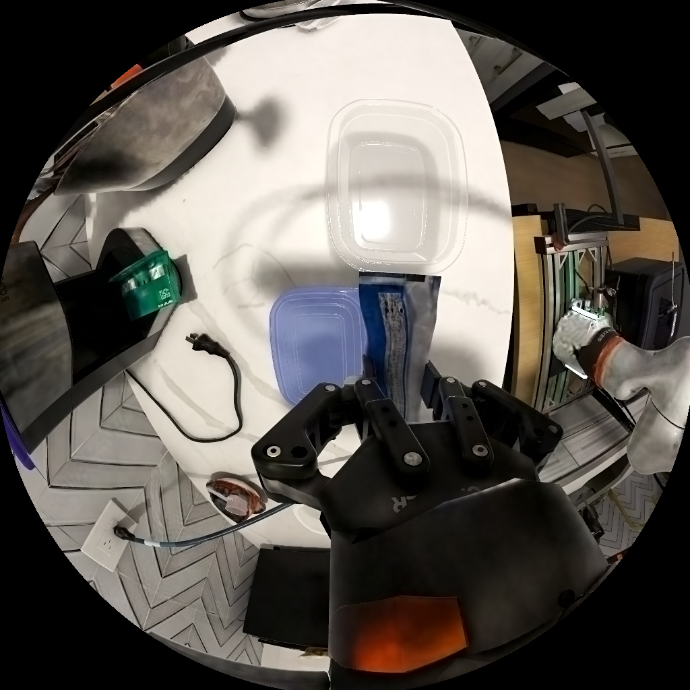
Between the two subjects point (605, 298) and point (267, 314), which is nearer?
point (267, 314)

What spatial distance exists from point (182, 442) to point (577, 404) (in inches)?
60.11

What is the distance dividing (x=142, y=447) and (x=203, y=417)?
179 mm

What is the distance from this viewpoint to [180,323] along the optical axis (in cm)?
27.4

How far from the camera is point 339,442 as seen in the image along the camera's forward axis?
34.5 centimetres

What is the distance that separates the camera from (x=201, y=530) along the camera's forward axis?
39.4 centimetres

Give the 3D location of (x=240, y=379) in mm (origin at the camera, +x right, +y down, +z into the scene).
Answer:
(-141, 47, 305)

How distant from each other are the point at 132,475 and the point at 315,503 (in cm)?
46.9

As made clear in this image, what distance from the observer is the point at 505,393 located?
10.7cm

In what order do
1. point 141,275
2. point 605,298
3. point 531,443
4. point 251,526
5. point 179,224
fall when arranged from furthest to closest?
point 251,526 > point 605,298 > point 179,224 > point 141,275 > point 531,443

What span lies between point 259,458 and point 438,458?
0.063m

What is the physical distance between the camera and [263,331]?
27.6 cm

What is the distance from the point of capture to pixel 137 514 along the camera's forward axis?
24.6cm

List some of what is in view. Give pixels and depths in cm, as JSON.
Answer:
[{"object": "clear container", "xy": [392, 158], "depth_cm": 19.4}]

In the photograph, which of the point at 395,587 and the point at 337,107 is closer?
the point at 395,587

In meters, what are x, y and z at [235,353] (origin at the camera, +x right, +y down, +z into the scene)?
(-0.141, 0.011, 0.289)

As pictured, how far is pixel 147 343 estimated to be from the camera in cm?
24.9

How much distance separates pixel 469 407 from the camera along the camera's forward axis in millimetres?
92
